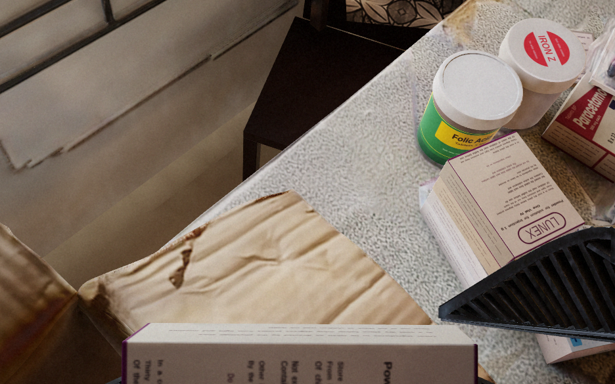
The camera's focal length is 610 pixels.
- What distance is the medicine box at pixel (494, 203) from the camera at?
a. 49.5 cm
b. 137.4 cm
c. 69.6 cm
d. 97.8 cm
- a
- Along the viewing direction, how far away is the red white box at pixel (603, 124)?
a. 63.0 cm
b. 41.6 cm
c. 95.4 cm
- a
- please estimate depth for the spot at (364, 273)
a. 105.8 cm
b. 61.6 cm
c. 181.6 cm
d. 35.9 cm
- d
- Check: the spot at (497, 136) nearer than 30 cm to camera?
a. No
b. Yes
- a
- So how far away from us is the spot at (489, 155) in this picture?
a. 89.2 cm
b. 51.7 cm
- b
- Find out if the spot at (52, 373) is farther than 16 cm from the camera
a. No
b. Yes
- b
